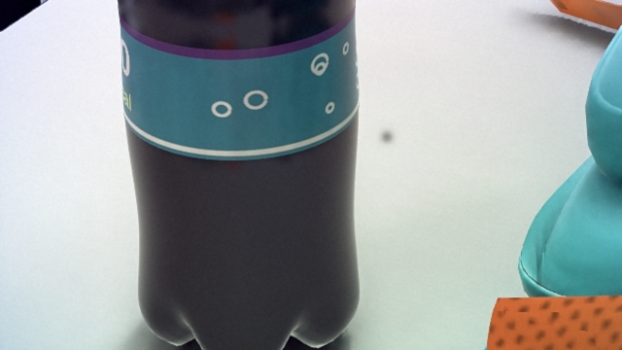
In terms of distance to the camera, which is greater: the point at (608, 183) or the point at (351, 336)?

The point at (351, 336).

In terms of distance to the camera, which is greater: the point at (90, 281) or the point at (596, 255)?

The point at (90, 281).

what is distance between the point at (351, 336) and the point at (465, 209)
(in centimeters)

7.6 centimetres.

Report the depth value at the point at (381, 86). (in centimeters)

74.6 centimetres.

How distant is the point at (381, 86) from the point at (608, 183)? (in centimeters)

23.5 centimetres.

In three-dimensional space, how far apart are the point at (596, 255) and the point at (45, 97)? (in centimeters)

29.6 centimetres.

Report the depth value at the point at (465, 209). (in centimeters)

67.3 centimetres.

